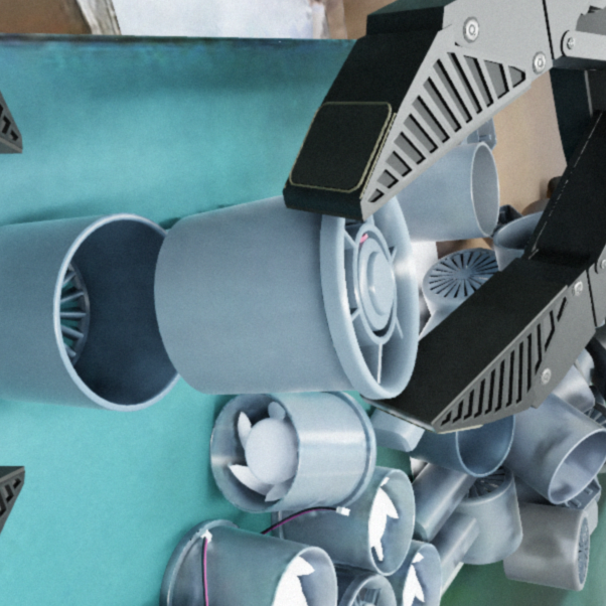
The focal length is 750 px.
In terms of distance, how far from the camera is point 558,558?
1.818ft

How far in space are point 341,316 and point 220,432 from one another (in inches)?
7.47

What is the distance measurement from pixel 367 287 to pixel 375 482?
20.0cm

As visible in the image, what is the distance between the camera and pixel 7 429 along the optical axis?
0.834 feet

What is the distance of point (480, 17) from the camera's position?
0.175 m

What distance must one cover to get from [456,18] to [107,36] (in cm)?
17.2

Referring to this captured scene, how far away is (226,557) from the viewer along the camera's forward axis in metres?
0.312

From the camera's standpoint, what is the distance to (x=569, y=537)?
1.821 feet

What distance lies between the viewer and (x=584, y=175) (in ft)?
0.812

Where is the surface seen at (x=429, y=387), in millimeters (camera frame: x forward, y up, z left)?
(205, -23, -34)

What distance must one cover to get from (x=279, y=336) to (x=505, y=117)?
571 millimetres

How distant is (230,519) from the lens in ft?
1.168

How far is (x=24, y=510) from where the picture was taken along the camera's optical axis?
259 millimetres

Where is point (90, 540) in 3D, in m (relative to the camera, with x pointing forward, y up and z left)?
(0.284, -0.091, 0.082)

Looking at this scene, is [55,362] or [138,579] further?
[138,579]

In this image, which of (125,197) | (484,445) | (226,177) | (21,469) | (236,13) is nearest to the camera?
(21,469)

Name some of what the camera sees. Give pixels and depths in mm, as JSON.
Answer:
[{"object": "gray cylinder", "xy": [241, 278], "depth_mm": 186}, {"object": "gray housing", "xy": [17, 339], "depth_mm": 214}]

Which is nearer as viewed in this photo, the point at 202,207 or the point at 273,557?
the point at 273,557
